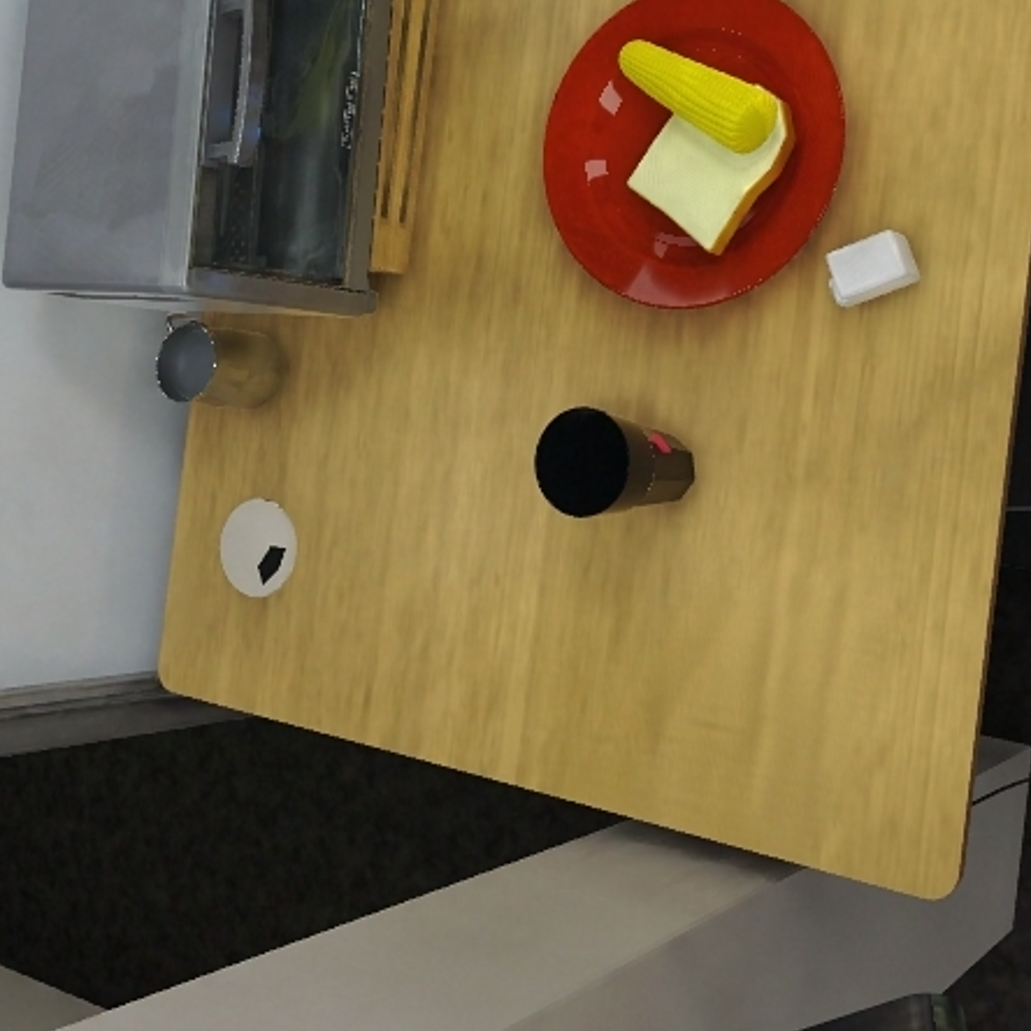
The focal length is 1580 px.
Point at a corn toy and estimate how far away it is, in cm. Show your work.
Location: (709, 91)
Edge pixels: (680, 117), (710, 67)
Apparent size = √((710 - 680)² + (117 - 67)²) = 58 px
Real size ≈ 4.3 cm
Distance = focal length · real size / apparent size = 1580 · 4.3 / 58 = 117.1 cm
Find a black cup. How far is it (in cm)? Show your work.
Location: (588, 463)
Edge pixels: (614, 413), (614, 513)
Apparent size = 513 - 413 = 100 px
Real size ≈ 7.0 cm
Distance = focal length · real size / apparent size = 1580 · 7.0 / 100 = 110.6 cm
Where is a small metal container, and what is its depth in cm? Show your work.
Location: (189, 349)
Edge pixels: (158, 353), (278, 379)
Apparent size = √((278 - 158)² + (379 - 353)²) = 123 px
Real size ≈ 10.7 cm
Distance = focal length · real size / apparent size = 1580 · 10.7 / 123 = 137.4 cm
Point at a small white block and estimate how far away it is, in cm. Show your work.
Location: (883, 261)
Edge pixels: (829, 284), (909, 252)
Apparent size = √((909 - 829)² + (284 - 252)²) = 86 px
Real size ≈ 6.2 cm
Distance = focal length · real size / apparent size = 1580 · 6.2 / 86 = 113.9 cm
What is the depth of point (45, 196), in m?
1.240
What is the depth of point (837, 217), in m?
1.176
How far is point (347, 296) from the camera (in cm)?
127.4
